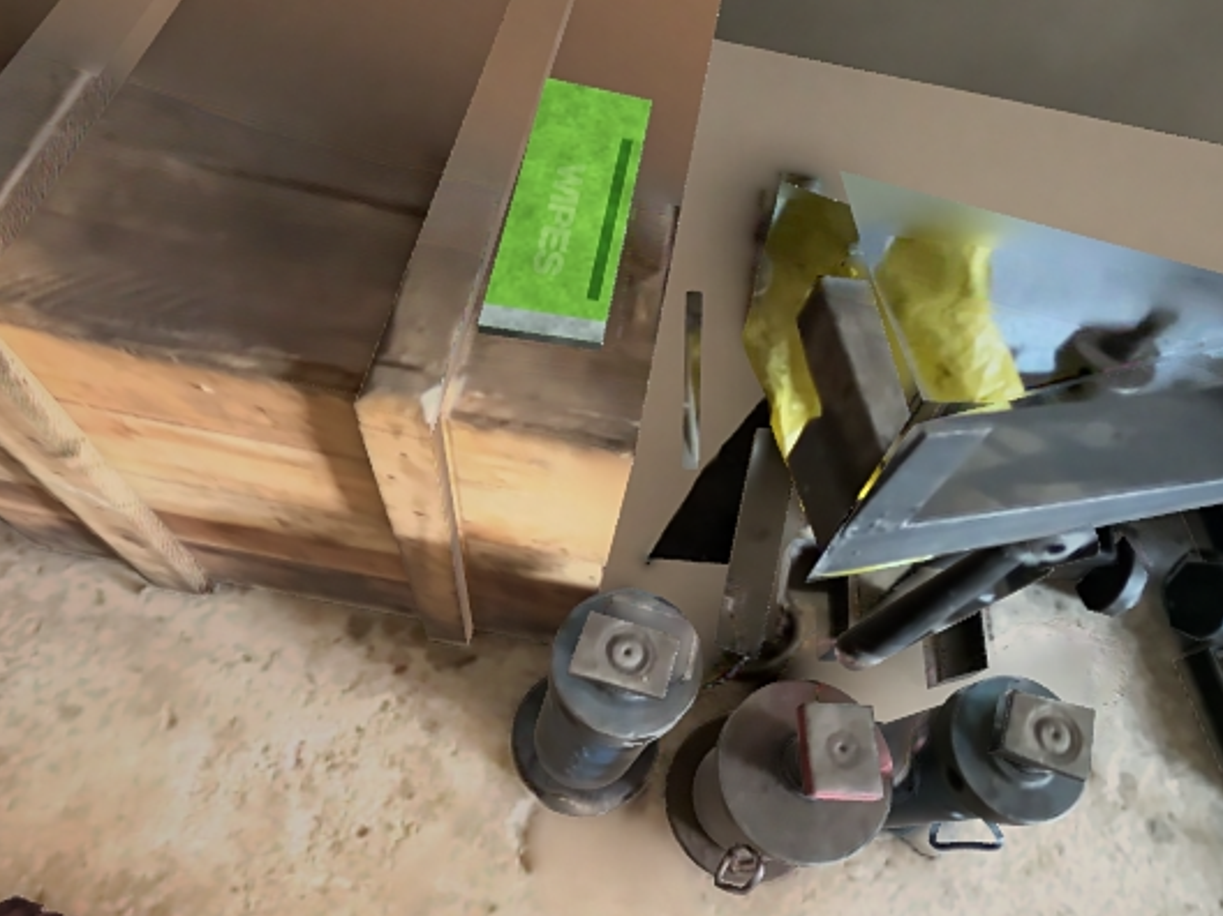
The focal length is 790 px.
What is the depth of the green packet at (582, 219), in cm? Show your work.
Real size ≈ 7.5 cm
Endpoints: (511, 204), (626, 229)
Size in pixels = √((626 - 511)² + (229 - 204)²) = 118 px
Distance = focal length · real size / size in pixels = 790 · 7.5 / 118 = 50.2 cm
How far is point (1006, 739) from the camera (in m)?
0.550
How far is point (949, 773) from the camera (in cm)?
60.0
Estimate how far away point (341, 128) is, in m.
0.518
